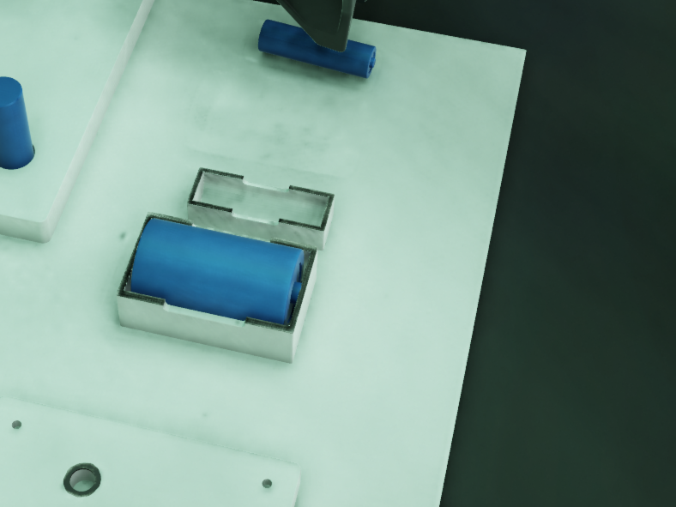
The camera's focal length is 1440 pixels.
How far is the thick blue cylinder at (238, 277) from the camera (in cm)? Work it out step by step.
Real size ≈ 6.1 cm
Edges: (134, 256), (299, 290)
Size in the image = √((299 − 134)² + (290 − 256)²) = 168 px
Distance from the camera = focal length × real size ÷ size in the image = 1440 × 6.1 ÷ 168 = 52.3 cm
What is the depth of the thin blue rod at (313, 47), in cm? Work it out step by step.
Real size ≈ 5.1 cm
Edges: (259, 33), (374, 63)
Size in the image = √((374 − 259)² + (63 − 33)²) = 119 px
Distance from the camera = focal length × real size ÷ size in the image = 1440 × 5.1 ÷ 119 = 61.7 cm
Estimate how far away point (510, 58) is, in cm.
62.6
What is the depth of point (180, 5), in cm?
64.7
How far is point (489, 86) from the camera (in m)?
0.615
